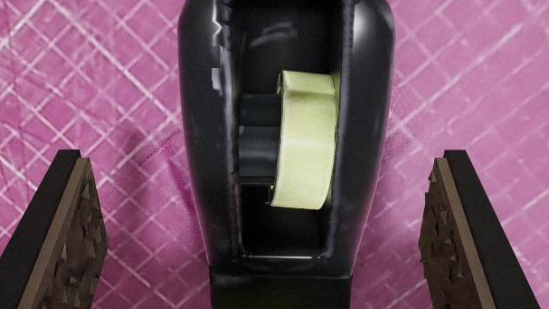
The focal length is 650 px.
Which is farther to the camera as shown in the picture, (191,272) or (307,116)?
(191,272)

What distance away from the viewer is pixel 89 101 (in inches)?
7.98

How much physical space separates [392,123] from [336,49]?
0.185 ft

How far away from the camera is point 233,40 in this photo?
0.479 feet

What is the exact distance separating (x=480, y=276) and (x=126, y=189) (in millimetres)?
138

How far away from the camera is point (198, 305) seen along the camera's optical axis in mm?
231

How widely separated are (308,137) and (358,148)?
1.2 centimetres

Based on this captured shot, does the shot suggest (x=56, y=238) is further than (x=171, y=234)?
No

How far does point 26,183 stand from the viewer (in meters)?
0.214

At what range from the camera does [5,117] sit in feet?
0.673

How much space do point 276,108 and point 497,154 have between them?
86 millimetres

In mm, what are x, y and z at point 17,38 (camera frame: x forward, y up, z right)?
(195, 35, -77)

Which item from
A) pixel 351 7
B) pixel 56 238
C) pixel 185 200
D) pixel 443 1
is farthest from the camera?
pixel 185 200

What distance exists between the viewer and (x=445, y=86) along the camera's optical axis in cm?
19.9

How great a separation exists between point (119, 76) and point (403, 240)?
0.351 ft

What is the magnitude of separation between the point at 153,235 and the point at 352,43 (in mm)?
112

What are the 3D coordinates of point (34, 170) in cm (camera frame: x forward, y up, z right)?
(21.2, -0.5, -7.8)

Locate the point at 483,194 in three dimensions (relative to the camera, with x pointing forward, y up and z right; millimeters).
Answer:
(116, -7, 37)

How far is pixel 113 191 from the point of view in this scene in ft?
0.704

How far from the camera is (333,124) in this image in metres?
0.150

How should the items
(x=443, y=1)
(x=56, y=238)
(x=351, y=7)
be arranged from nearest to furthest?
(x=56, y=238) → (x=351, y=7) → (x=443, y=1)

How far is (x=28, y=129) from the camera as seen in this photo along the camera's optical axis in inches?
8.13

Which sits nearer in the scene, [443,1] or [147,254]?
[443,1]
